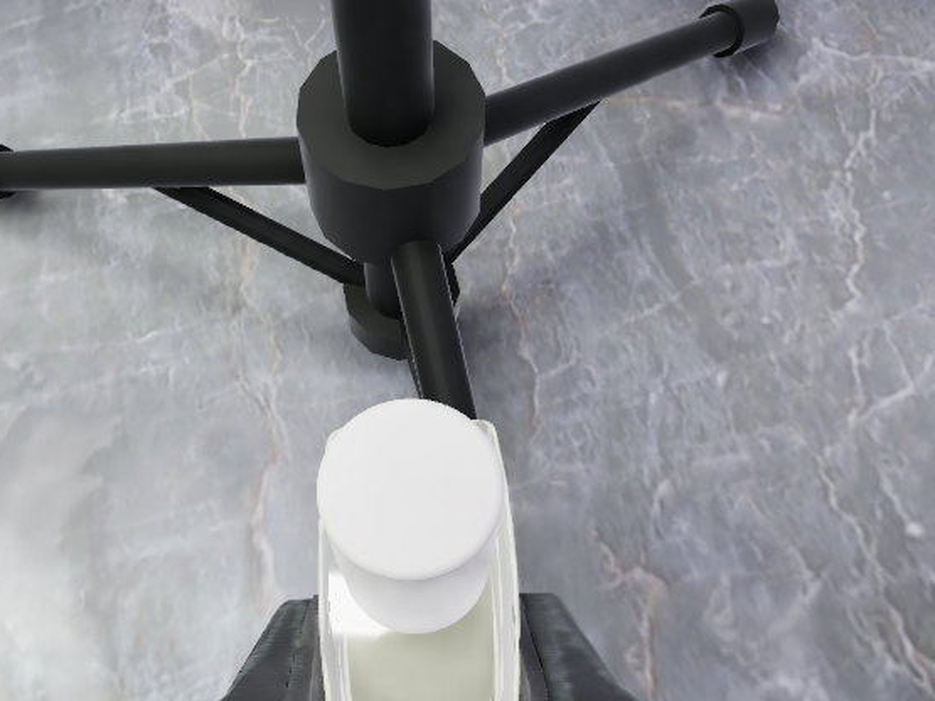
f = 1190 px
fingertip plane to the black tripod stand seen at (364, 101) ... 0.058 meters
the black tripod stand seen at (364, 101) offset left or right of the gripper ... left 0.008 meters
